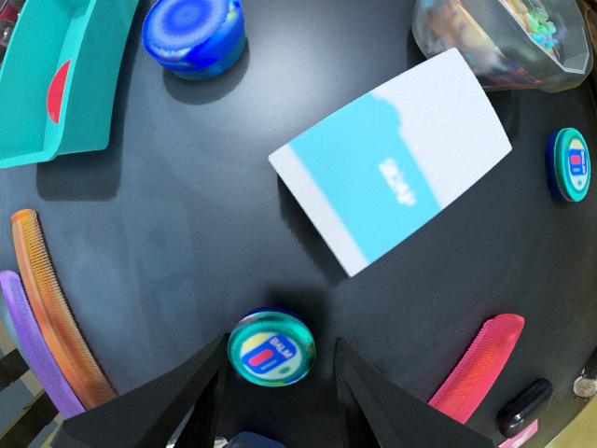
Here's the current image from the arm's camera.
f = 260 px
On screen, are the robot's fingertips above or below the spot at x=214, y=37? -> The robot's fingertips appear below the spot at x=214, y=37 in the photo.
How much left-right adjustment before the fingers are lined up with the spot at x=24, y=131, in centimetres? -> About 13 cm to the left, I think.
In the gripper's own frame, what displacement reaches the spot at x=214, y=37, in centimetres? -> In the end effector's own frame, reaching the spot at x=214, y=37 takes a move of 2 cm to the left, 12 cm up and 1 cm forward.
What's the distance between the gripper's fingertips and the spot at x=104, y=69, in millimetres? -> The fingertips are 142 mm from the spot at x=104, y=69.
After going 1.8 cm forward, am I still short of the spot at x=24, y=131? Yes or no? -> no
